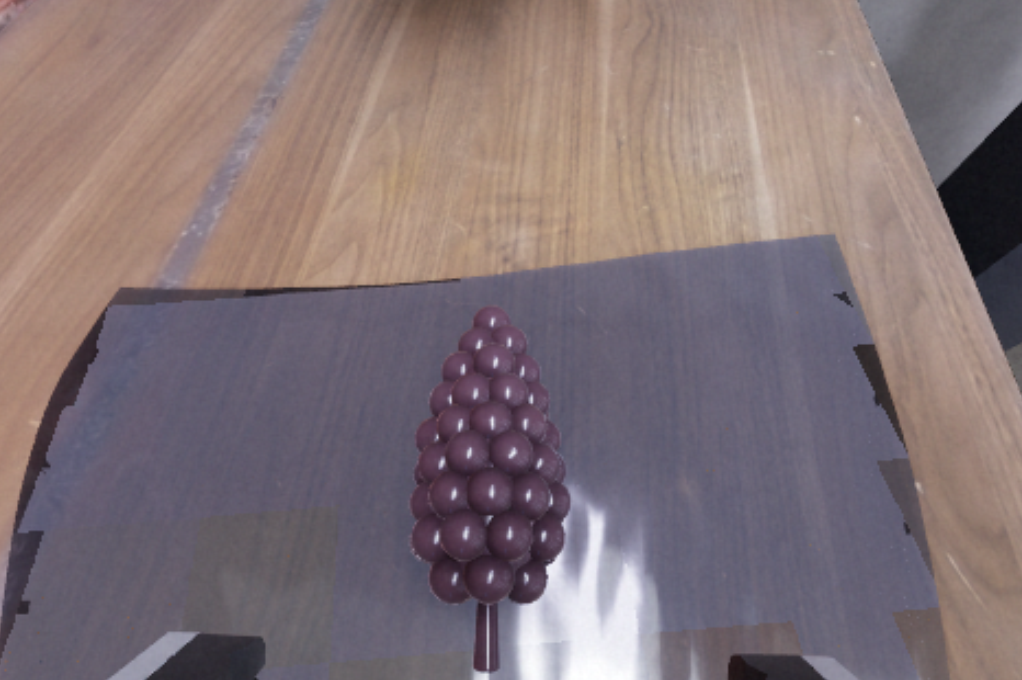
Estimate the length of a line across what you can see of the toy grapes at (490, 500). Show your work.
Physical size: about 14.1 cm
Endpoints: (490, 304), (490, 672)
Size in the image = 672 - 304 = 368 px
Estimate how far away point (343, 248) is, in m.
0.31
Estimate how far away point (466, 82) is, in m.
0.39
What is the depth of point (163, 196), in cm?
33.2
